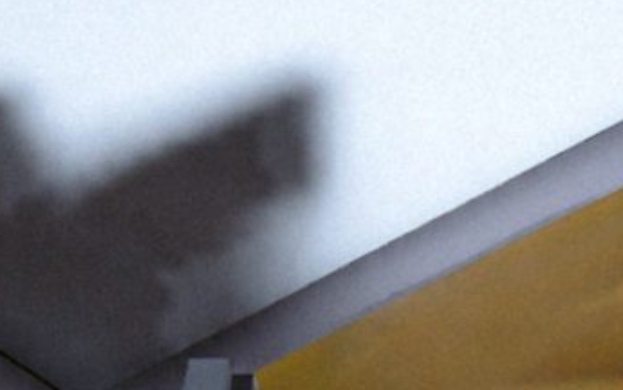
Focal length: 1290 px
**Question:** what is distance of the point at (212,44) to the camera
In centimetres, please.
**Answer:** 17 centimetres.

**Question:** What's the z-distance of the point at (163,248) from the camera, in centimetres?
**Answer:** 20 centimetres.

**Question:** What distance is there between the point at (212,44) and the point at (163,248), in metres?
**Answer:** 0.04 metres.

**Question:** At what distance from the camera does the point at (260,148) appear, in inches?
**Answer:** 7 inches.

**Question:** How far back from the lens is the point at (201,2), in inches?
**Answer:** 7 inches.

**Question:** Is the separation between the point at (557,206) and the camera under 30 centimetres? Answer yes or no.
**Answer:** Yes.

